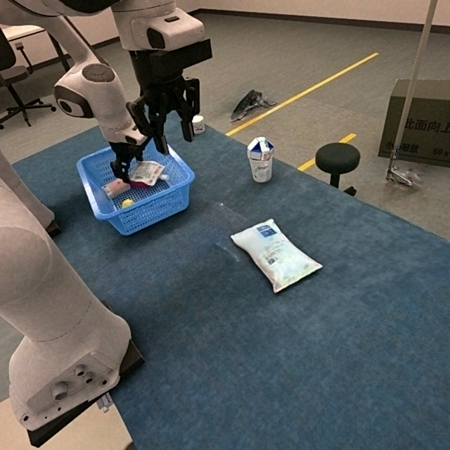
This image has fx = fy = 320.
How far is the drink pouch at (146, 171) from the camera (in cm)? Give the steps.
True size ≈ 9.1 cm
Edge pixels: (141, 187), (150, 161)
Size in pixels = √((150 - 141)² + (187 - 161)²) = 28 px
Distance = focal length × true size / size in pixels = 320 × 9.1 / 28 = 104.0 cm
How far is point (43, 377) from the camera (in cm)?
49.5
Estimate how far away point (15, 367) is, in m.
0.519
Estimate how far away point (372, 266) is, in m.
0.667
